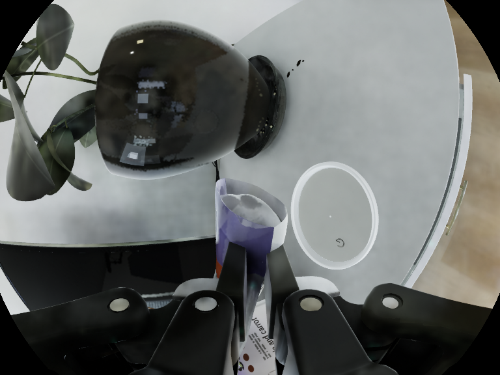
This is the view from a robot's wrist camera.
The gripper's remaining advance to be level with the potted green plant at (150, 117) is 0.08m.
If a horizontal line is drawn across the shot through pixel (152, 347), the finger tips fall above it.
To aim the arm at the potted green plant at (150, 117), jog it 0.09m to the left and 0.09m up.
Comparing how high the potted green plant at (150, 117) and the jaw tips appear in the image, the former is higher.
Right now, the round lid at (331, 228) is 0.14m from the gripper tips.
